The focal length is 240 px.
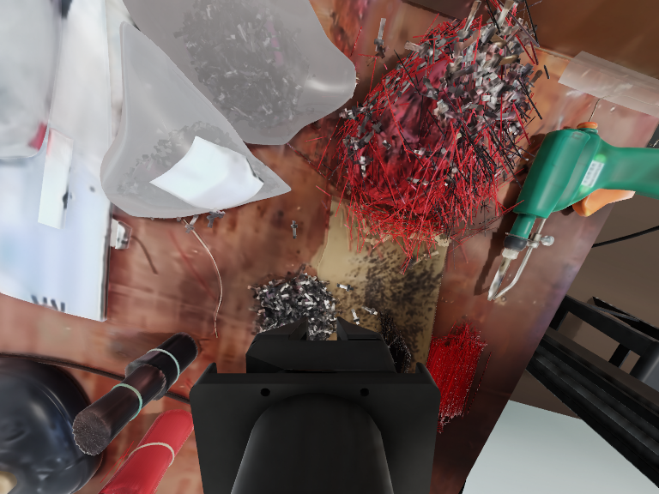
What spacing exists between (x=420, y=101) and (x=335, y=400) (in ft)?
0.662

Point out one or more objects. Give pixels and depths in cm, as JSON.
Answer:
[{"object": "green soldering gun", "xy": [548, 185], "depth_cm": 23.1}, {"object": "white flat strip", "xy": [52, 207], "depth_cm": 25.1}]

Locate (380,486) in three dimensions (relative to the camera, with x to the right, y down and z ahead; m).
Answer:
(0.016, 0.074, 0.073)

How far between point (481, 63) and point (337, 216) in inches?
6.45

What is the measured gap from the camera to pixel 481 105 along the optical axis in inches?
6.80

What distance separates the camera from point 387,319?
0.281m

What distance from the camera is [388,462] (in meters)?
0.104

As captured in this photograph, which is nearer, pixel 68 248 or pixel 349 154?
pixel 349 154

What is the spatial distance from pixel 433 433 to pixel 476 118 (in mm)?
194

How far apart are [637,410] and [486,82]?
0.576 meters

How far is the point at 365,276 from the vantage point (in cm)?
27.8

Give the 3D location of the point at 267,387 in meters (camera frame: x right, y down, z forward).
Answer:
(-0.025, 0.056, 0.095)

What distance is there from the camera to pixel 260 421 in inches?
3.71

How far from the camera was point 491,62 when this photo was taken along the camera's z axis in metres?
0.132

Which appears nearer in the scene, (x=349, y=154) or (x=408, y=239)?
(x=349, y=154)

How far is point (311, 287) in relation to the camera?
0.901 feet

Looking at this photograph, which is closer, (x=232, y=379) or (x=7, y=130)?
(x=232, y=379)

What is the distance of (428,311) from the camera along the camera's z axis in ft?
0.933
